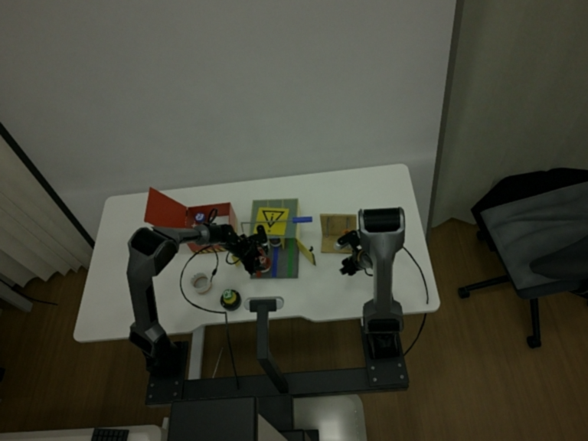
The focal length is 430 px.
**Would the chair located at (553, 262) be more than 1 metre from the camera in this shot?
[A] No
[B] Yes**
[B]

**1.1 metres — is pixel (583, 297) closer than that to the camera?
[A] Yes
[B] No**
[B]

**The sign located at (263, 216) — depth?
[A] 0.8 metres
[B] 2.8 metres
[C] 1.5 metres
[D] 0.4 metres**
[C]

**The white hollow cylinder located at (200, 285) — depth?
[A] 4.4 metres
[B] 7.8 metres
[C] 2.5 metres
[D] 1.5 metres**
[D]

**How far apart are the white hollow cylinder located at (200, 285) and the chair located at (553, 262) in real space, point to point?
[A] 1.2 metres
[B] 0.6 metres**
[A]

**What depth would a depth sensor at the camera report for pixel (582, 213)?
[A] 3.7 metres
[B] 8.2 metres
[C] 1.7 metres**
[C]

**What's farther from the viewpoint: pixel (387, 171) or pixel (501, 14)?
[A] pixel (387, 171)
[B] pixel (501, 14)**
[A]

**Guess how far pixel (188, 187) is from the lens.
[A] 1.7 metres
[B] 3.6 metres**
[A]

